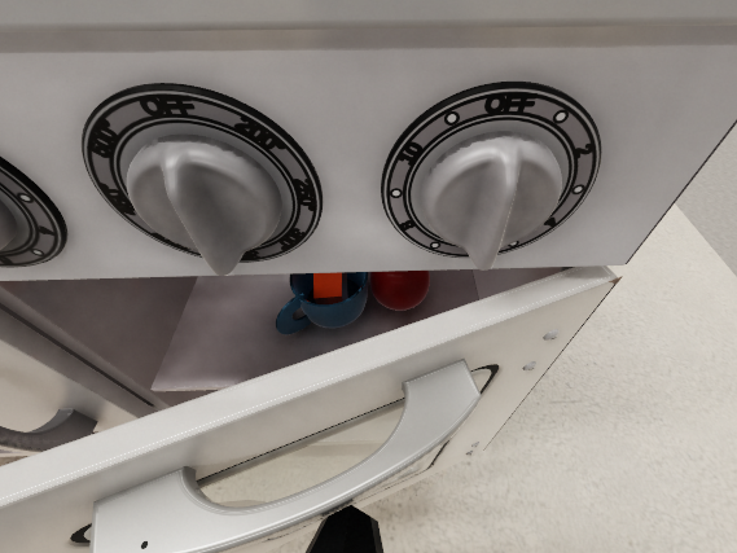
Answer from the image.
how far the surface at (553, 343) from gripper fingers
Use meters. -> The fingertips are 0.117 m from the surface at (553, 343).
how far the surface at (141, 368) from gripper fingers
Use meters. -> The fingertips are 0.189 m from the surface at (141, 368).
